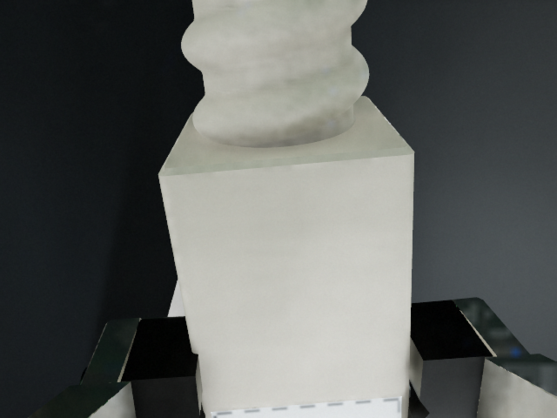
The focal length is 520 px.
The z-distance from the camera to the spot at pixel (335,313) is 6.8 centimeters.
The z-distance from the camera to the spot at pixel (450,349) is 7.0 centimeters.
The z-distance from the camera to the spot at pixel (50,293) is 17.0 centimeters.
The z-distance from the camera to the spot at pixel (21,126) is 14.8 centimeters.
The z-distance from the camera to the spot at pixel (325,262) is 6.5 centimeters.
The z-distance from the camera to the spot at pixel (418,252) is 16.8 centimeters.
